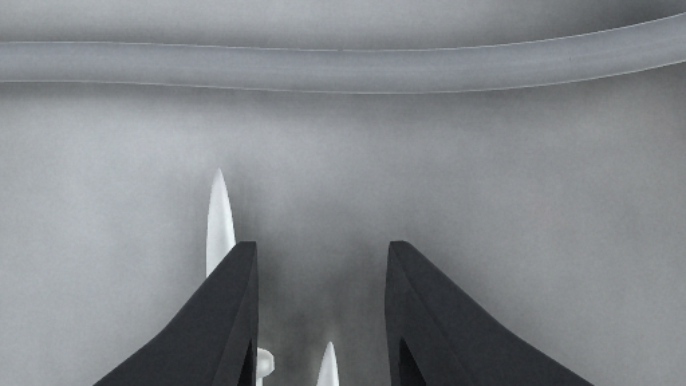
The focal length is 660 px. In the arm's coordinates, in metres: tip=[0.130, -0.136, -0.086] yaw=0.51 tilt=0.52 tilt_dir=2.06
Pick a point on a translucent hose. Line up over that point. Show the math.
Translucent hose: at (245, 67)
Where the gripper would land: (319, 262)
Offset right in the image ≈ -0.011 m
Offset up in the image ≈ 0.033 m
Image right, in the arm's axes = (cos(yaw), sin(yaw)) = (cos(0.51), sin(0.51)) = (0.873, 0.488)
Image up, in the arm's axes = (-sin(yaw), cos(yaw)) = (-0.488, 0.873)
Move = offset right × image right + offset up × image up = -0.011 × (0.873, 0.488) + 0.033 × (-0.488, 0.873) = (-0.026, 0.023) m
Target = tip + move = (0.130, -0.136) + (-0.026, 0.023) = (0.104, -0.113) m
Length of the move = √((-0.026)² + 0.023²) = 0.035 m
Lined up before moving (within 0.02 m)? 0.035 ≥ 0.02, so no
